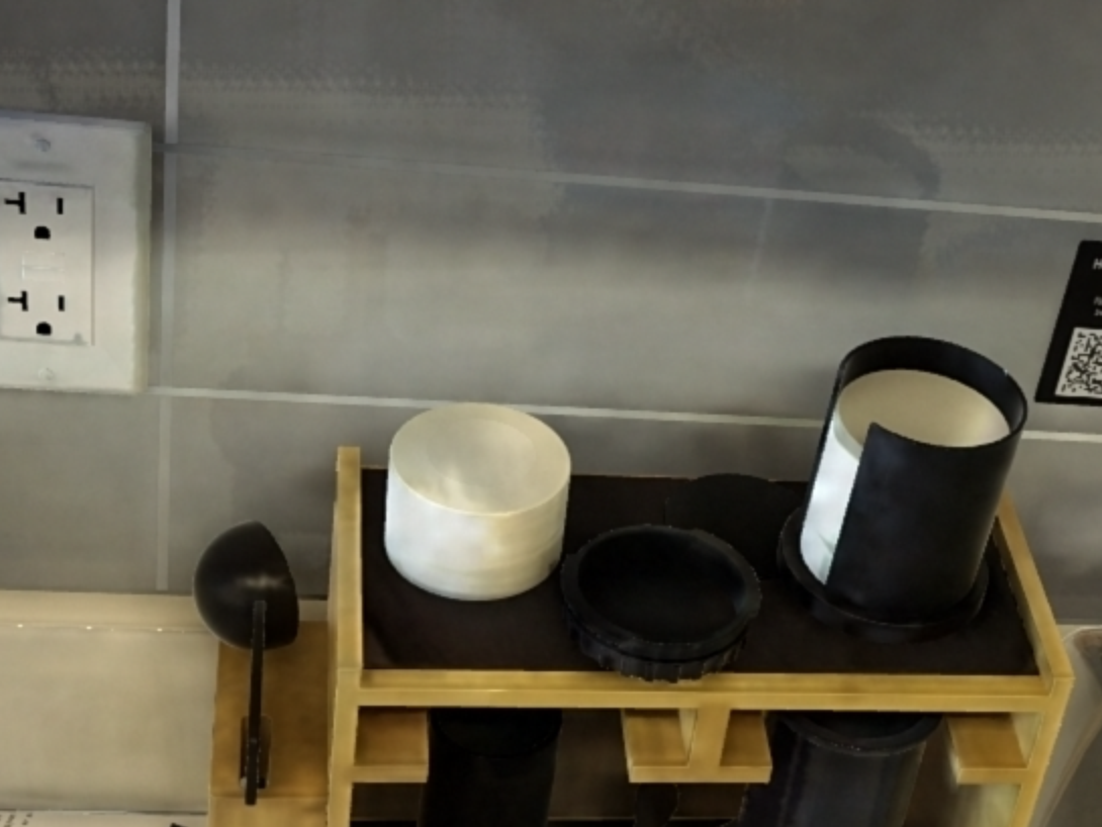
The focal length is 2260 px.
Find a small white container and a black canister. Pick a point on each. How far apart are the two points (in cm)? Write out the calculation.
Small white container: at (488, 532), depth ≈ 76.0 cm
Black canister: at (878, 510), depth ≈ 77.3 cm
Offset across the image ≈ 13.2 cm
Depth offset = 77.3 - 76.0 = 1.3 cm
Straight-line distance = sqrt(offset across the image^2 + depth offset^2) = sqrt(13.2^2 + 1.3^2) = 13.3 cm
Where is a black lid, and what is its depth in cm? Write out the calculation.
Pixel: (672, 597)
Edges: (562, 604), (760, 604)
Apparent size = 760 - 562 = 198 px
True size ≈ 6.8 cm
Depth = focal length * true size / apparent size = 2260 * 6.8 / 198 = 77.6 cm
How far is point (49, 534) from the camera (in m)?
0.862
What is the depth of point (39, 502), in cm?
85.2
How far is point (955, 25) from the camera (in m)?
0.788
